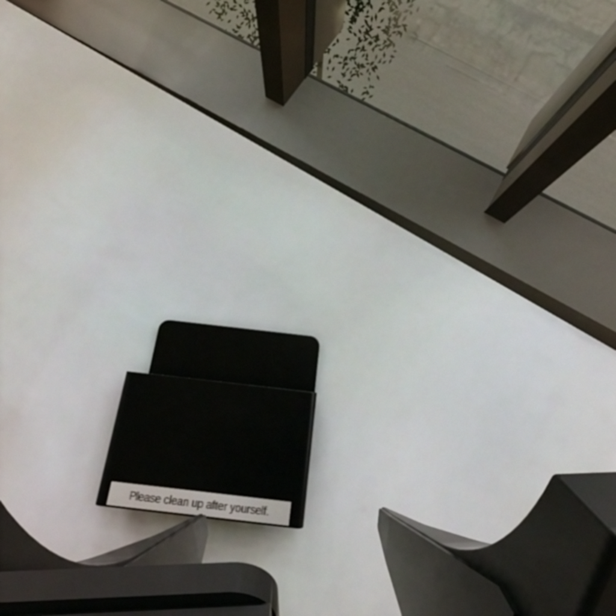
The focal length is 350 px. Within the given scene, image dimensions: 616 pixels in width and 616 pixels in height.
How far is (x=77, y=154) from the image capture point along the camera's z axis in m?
0.307

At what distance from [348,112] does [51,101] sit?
96.2 cm

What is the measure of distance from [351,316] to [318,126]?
99.1 centimetres

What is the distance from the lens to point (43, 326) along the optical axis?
0.883ft

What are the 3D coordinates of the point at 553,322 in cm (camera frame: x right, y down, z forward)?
(19.6, 1.1, 28.0)

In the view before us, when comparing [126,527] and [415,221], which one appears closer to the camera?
[126,527]

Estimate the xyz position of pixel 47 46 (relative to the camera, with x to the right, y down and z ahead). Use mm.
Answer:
(-250, -251, 335)

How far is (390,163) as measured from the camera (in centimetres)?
106.1

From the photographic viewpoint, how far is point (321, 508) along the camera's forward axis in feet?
0.796

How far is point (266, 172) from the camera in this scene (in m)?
0.307

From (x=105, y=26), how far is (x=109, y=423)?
146.6 cm

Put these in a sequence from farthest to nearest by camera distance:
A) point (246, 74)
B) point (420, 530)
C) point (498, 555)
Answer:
point (246, 74)
point (420, 530)
point (498, 555)

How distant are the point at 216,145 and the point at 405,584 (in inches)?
12.89

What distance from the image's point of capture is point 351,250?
291 millimetres

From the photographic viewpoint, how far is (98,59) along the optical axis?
0.332 metres

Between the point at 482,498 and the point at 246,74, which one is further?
the point at 246,74

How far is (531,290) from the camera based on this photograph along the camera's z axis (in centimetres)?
99.3
